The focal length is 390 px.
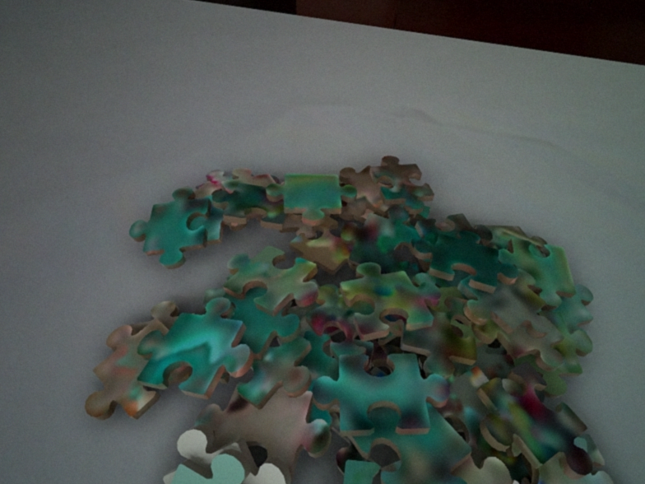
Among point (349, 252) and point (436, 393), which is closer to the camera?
point (436, 393)

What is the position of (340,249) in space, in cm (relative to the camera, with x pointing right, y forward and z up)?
(0.4, 9.2, -0.2)

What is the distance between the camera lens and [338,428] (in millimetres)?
65

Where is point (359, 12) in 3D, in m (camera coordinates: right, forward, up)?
(0.104, 1.073, 0.618)

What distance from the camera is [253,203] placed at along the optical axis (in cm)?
9.3

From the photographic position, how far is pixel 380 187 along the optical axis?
0.329 ft

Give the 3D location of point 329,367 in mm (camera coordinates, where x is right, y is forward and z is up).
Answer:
(1, 69, -22)

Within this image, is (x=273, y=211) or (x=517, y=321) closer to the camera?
(x=517, y=321)

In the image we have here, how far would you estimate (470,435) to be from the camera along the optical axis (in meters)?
0.060

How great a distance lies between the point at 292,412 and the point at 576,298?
6.8cm

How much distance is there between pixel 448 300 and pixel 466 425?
23mm

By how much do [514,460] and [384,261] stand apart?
0.146 ft

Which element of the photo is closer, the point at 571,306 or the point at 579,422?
the point at 579,422

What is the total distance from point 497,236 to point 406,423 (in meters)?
0.057

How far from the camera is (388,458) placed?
61mm

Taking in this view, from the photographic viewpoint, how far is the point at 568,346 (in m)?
0.073

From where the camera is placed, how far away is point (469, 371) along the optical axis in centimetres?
6.6

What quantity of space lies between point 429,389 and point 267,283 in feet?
0.114

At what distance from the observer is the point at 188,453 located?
2.22 inches

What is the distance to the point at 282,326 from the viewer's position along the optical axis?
0.226 ft
